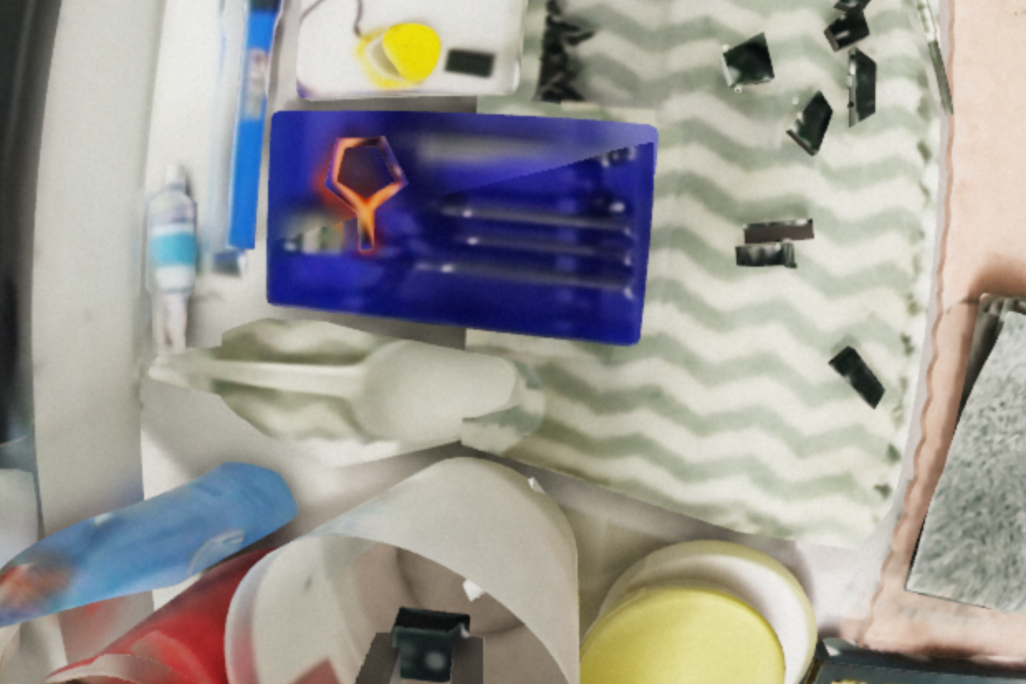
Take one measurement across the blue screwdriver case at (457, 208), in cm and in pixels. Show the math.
Physical size ≈ 6.8 cm
Edge pixels: (448, 326), (466, 112)
Apparent size = √((466 − 448)² + (326 − 112)²) = 215 px
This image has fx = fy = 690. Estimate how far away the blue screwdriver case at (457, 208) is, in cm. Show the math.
Depth = focal length × physical size ÷ apparent size = 690 × 6.8 ÷ 215 = 21.8 cm
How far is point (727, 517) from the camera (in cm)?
20.5
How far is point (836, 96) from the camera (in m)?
0.187
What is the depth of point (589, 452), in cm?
21.3
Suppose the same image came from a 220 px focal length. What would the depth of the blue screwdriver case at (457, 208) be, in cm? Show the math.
Depth = focal length × physical size ÷ apparent size = 220 × 6.8 ÷ 215 = 7.0 cm
